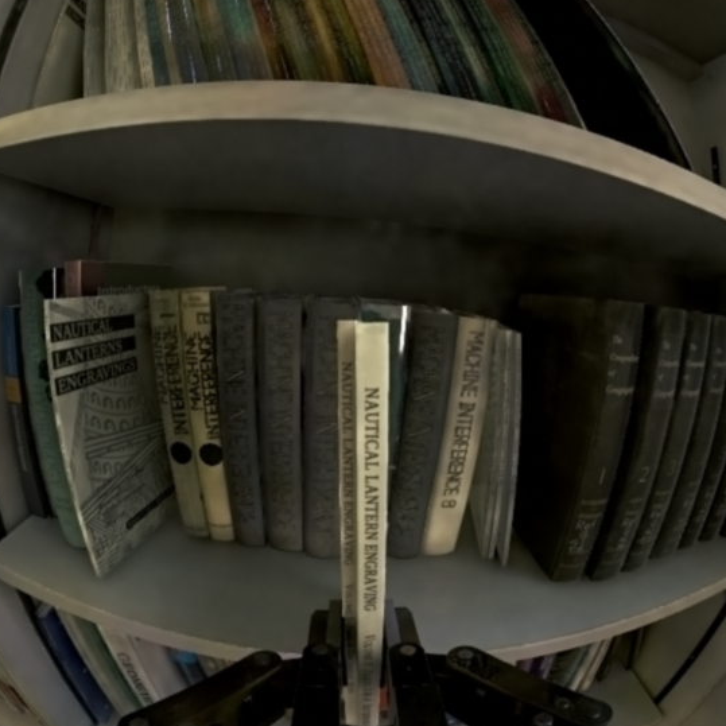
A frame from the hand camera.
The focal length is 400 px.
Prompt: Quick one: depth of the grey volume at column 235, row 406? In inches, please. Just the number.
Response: 13.5

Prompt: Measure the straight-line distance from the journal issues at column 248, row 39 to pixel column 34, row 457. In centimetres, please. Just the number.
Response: 45.8

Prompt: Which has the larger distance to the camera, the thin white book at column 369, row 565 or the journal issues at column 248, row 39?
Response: journal issues

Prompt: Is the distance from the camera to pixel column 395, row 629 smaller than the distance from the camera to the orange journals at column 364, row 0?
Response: Yes

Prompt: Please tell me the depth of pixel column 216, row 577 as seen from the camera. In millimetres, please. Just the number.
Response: 318

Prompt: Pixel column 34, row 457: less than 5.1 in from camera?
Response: No

